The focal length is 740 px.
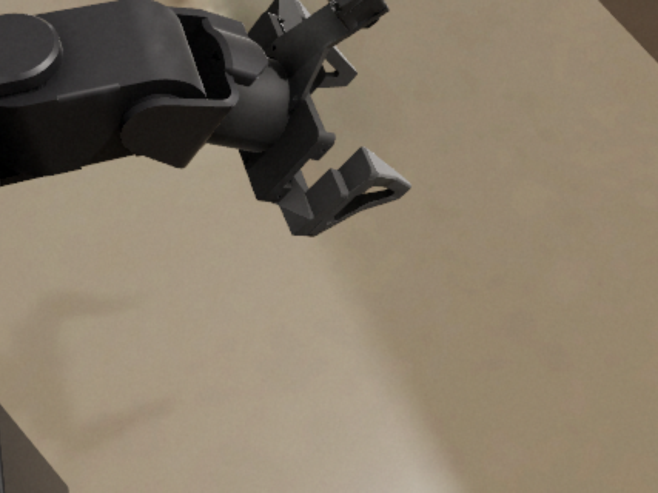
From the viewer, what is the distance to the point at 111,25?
0.37 m

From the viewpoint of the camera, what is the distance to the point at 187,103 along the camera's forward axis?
368mm

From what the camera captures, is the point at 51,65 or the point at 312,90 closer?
the point at 51,65

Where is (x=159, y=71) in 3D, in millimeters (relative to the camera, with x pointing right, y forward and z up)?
(-83, 360, 86)

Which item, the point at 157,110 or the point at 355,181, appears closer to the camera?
the point at 157,110

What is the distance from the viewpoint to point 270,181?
43.8 cm

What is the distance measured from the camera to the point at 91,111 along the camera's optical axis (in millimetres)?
360

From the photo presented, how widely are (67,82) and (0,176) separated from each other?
2.97 inches

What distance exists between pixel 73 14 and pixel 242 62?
88 millimetres

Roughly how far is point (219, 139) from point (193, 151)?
20mm

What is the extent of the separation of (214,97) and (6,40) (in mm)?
105

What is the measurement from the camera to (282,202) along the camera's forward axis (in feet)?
1.48

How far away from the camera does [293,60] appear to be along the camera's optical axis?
0.42m

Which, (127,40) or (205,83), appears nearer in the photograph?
(127,40)

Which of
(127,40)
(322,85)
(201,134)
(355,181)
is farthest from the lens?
(322,85)

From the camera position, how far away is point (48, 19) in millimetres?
369

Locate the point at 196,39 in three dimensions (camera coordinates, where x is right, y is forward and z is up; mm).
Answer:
(-75, 414, 116)

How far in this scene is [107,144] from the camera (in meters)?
0.39

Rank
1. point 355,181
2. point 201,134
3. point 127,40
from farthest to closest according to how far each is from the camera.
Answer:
point 355,181 > point 201,134 > point 127,40

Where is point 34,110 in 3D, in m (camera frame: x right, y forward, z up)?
(-0.139, 0.347, 0.064)

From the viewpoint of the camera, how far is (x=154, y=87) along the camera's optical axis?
1.184 feet

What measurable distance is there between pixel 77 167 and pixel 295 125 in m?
0.12

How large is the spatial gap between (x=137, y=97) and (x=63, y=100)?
35 mm
